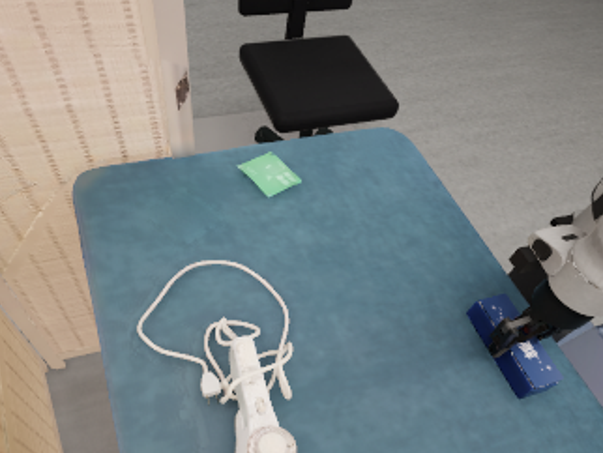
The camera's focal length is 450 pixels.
1. What's the as-the-crow-flies distance from the green packet at (266, 176) to point (263, 438)? In mm, please. Reply in plain English.
The distance of the green packet at (266, 176) from point (263, 438) is about 545 millimetres.
2. What's the as-the-crow-flies distance from point (27, 403) to point (44, 390)? In mm, please. Reply in plain English.
The distance of point (27, 403) from point (44, 390) is about 230 millimetres.
3. What's the as-the-crow-flies distance from point (87, 294) to the white garment steamer at (266, 448)? In mm, please. Reply in plain English.
The distance of point (87, 294) from the white garment steamer at (266, 448) is about 828 millimetres.
4. What's the as-the-crow-flies distance from point (264, 440) to point (294, 34)? In mm, please. Reply in plain English.
The distance of point (264, 440) from point (294, 34) is about 1674 millimetres.
5. Which sits further from the lens, the white garment steamer at (266, 448) or the green packet at (266, 176)? Reply in plain English.
Of the green packet at (266, 176) and the white garment steamer at (266, 448), the camera is farther from the green packet.
6. For point (264, 440) and point (87, 294), which is farther from the camera? Reply in plain English.
For point (264, 440) versus point (87, 294), the deeper object is point (87, 294).
7. Tell me the distance from the camera to point (294, 34). In mm, please. Reply in plain English.
The photo places point (294, 34) at a depth of 1869 millimetres.
8. Could you check which is nearer to the camera, point (263, 438) or point (44, 390)? Reply in plain English.
Between point (44, 390) and point (263, 438), the nearer to the camera turns out to be point (263, 438).
